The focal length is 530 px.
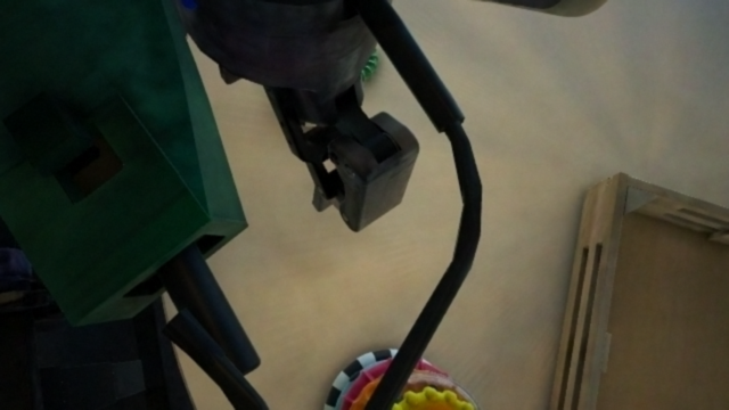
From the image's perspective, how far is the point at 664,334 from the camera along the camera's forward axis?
18.91 inches

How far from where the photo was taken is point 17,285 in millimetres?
467

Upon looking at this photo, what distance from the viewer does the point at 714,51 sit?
56.9cm

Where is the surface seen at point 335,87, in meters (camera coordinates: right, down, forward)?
(-0.010, -0.042, 0.188)

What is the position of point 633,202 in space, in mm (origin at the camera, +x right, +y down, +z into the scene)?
(230, -2, 452)

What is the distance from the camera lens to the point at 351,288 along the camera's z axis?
0.453 m

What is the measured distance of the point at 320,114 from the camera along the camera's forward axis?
7.87 inches

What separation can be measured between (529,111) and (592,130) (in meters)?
0.068

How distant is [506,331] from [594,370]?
7.7 cm

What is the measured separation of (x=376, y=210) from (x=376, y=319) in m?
0.242

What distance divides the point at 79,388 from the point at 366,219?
2.702ft

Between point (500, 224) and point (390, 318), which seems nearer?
point (390, 318)

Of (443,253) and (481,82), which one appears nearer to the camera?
(443,253)

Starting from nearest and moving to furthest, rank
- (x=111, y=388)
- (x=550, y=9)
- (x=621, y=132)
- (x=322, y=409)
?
1. (x=550, y=9)
2. (x=322, y=409)
3. (x=621, y=132)
4. (x=111, y=388)

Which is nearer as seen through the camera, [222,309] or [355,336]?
[222,309]

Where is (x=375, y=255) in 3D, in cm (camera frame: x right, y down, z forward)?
(0.9, 4.4, 46.2)

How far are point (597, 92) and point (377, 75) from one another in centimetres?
22.6

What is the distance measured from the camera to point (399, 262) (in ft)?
1.523

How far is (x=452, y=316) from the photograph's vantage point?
0.460 m

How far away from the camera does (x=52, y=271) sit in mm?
106

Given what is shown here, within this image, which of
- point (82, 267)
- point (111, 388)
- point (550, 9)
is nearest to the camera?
point (82, 267)

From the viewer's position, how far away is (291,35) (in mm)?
152

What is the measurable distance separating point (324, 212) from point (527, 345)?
0.213 m
